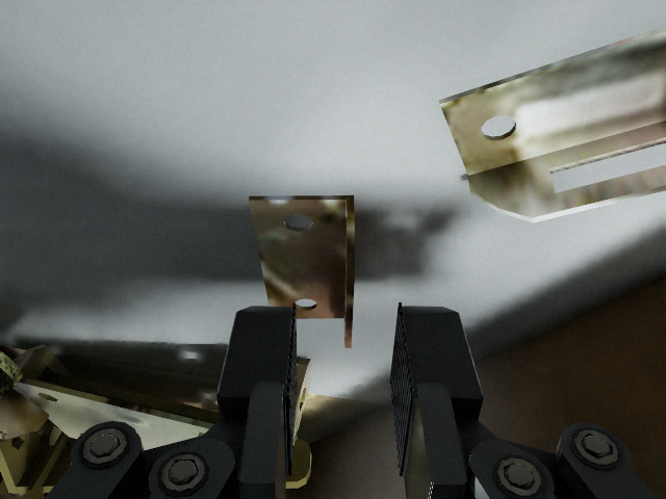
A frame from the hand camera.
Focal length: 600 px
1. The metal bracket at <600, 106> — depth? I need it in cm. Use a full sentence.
The distance between the lens and the metal bracket at <600, 106> is 7.9 cm.
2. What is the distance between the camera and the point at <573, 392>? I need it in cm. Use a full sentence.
Looking through the camera, the point at <573, 392> is about 12.1 cm away.
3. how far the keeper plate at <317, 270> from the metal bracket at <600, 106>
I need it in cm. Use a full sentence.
A string stretched from the keeper plate at <317, 270> to the metal bracket at <600, 106> would measure 5.5 cm.
